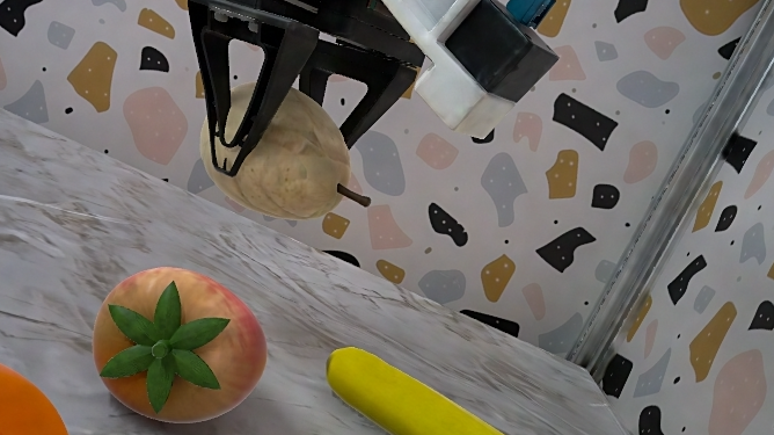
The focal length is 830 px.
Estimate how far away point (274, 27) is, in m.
0.344
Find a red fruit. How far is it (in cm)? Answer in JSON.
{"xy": [203, 362], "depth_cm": 26.8}
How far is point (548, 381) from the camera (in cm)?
56.0
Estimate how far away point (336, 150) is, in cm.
38.1
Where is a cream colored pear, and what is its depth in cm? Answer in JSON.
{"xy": [284, 185], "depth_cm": 37.1}
